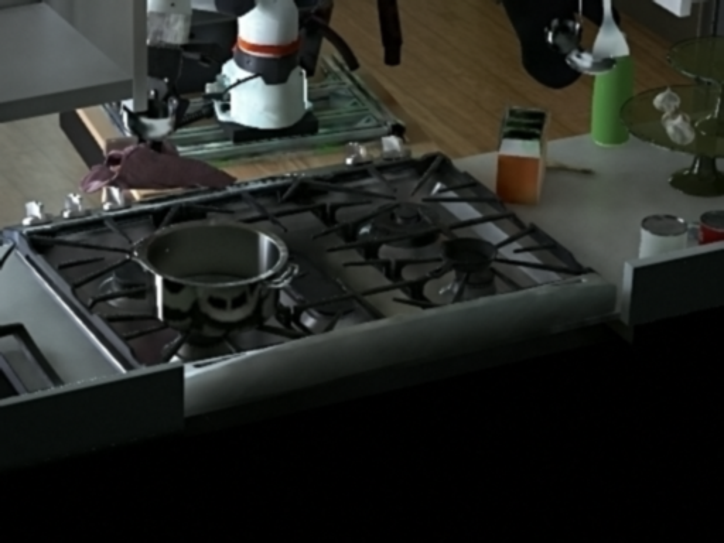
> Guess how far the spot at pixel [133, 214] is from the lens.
roughly 4.48 m
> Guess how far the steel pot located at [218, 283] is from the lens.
roughly 4.25 m
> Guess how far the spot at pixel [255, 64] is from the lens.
roughly 5.11 m
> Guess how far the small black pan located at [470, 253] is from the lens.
roughly 4.38 m
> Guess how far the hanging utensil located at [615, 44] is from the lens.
roughly 4.18 m
